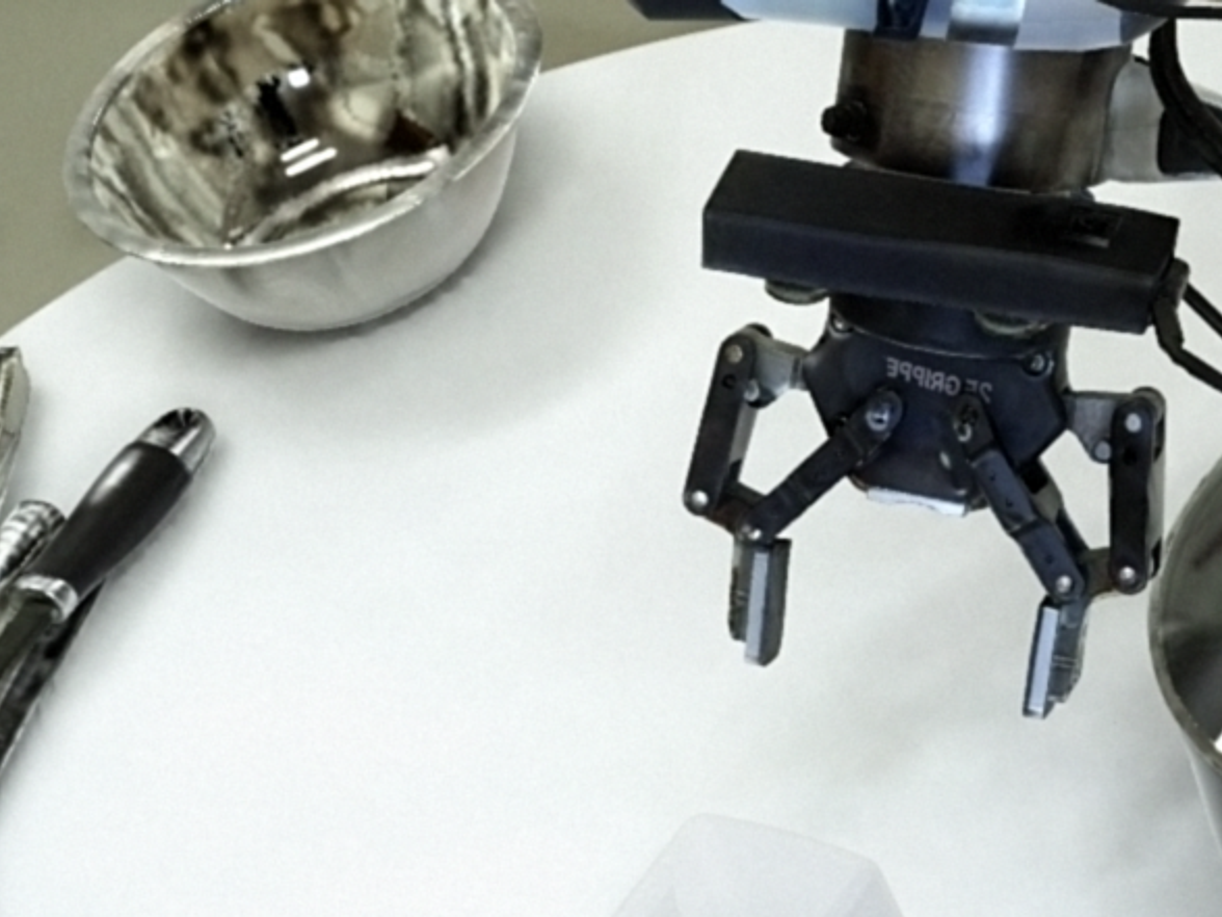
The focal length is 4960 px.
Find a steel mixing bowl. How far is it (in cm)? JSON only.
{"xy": [366, 159], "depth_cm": 206.8}
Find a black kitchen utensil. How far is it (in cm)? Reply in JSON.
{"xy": [173, 448], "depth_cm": 194.3}
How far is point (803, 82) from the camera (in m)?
2.024
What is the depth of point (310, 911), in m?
1.761
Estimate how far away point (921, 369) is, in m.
1.509
